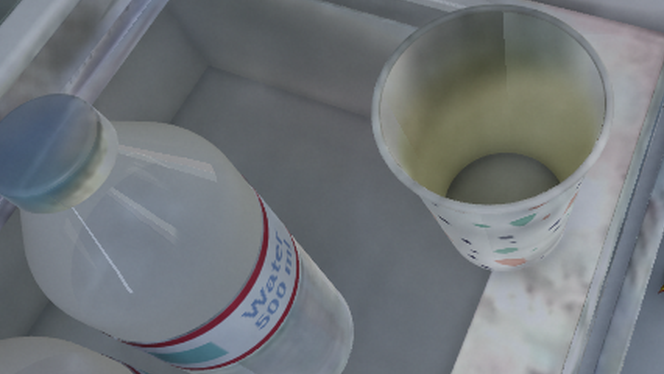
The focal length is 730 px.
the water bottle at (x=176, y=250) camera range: 21.2 cm
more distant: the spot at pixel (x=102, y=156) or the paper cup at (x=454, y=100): the paper cup at (x=454, y=100)
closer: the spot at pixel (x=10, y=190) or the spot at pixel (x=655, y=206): the spot at pixel (x=10, y=190)
